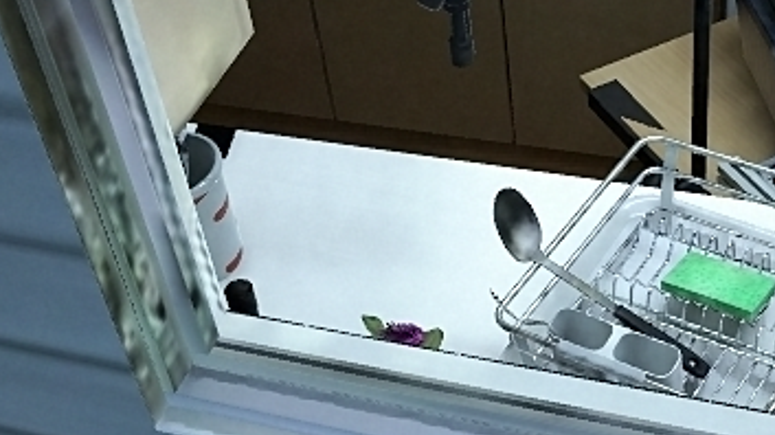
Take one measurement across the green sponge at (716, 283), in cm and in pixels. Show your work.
True span ≈ 12.1 cm
Opposite edges: (671, 269), (767, 300)
Span in pixels = √((767 - 671)² + (300 - 269)²) = 101 px
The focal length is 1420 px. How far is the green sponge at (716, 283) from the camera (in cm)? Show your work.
Distance from the camera = focal length · true span / span in pixels = 1420 · 12.1 / 101 = 170.1 cm
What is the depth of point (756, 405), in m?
1.634
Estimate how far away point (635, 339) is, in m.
1.560
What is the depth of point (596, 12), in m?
2.951
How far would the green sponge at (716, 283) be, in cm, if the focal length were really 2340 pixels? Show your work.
Distance from the camera = focal length · true span / span in pixels = 2340 · 12.1 / 101 = 280.3 cm
